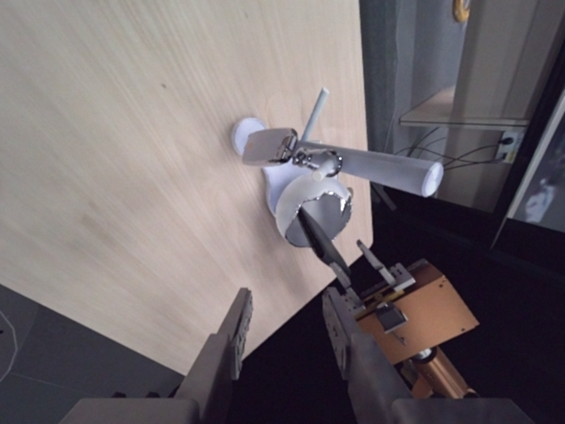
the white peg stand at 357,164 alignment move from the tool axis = Right: 5.0 cm / up: 7.8 cm
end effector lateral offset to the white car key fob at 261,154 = Left: 2.4 cm
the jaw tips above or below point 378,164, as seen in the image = Below
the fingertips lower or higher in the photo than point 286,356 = Higher
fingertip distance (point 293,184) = 22.9 cm
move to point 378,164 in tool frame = Right: 5.9 cm / up: 7.7 cm / forward: 3.0 cm
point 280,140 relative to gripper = Left: 0.5 cm / up: 10.5 cm / forward: 10.2 cm
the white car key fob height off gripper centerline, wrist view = Up: 9.3 cm
